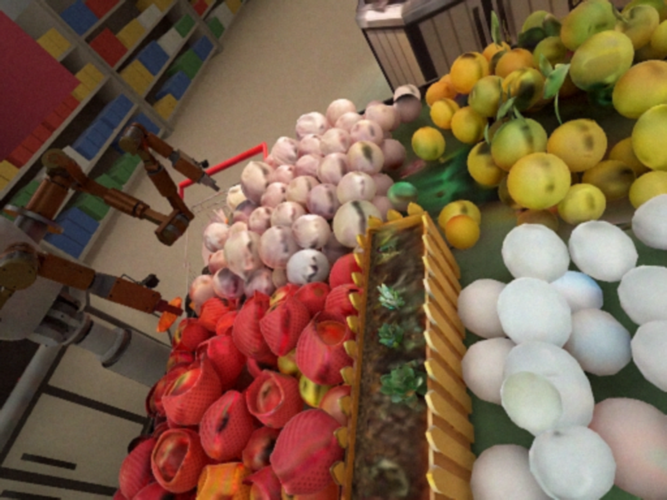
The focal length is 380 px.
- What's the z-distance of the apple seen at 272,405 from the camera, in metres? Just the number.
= 0.58
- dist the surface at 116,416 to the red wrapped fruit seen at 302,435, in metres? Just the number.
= 2.11
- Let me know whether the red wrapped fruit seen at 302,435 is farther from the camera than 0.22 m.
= Yes
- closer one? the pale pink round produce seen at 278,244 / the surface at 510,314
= surface at 510,314
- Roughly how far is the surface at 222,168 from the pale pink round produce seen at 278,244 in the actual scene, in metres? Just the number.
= 0.97
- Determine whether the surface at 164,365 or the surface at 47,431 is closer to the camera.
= surface at 164,365
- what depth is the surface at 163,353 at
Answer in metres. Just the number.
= 1.55
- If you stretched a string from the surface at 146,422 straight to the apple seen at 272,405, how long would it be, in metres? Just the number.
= 2.05
